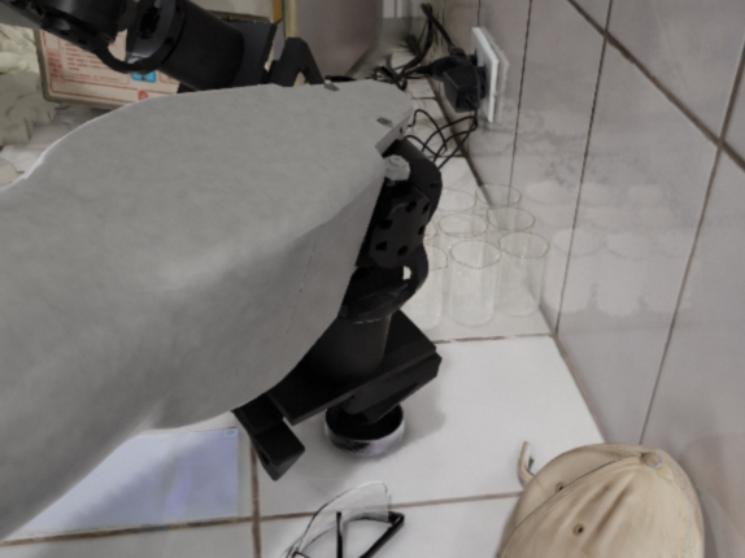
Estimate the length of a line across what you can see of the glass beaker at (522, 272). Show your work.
Real size ≈ 8.3 cm
Endpoints: (519, 316), (525, 231)
Size in the image = √((525 - 519)² + (316 - 231)²) = 85 px
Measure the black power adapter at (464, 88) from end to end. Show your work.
Real size ≈ 4.8 cm
Endpoints: (444, 90), (486, 86)
Size in the image = √((486 - 444)² + (90 - 86)²) = 42 px
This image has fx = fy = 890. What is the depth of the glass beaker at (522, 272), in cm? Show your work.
Distance from the camera = focal length · real size / size in the image = 890 · 8.3 / 85 = 86.9 cm
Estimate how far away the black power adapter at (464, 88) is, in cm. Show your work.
Distance from the camera = focal length · real size / size in the image = 890 · 4.8 / 42 = 101.7 cm
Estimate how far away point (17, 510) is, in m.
0.25
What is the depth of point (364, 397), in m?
0.52
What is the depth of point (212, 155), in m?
0.32
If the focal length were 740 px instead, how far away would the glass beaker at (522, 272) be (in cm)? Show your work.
Distance from the camera = focal length · real size / size in the image = 740 · 8.3 / 85 = 72.3 cm
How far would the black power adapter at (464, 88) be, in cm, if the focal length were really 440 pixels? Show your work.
Distance from the camera = focal length · real size / size in the image = 440 · 4.8 / 42 = 50.3 cm
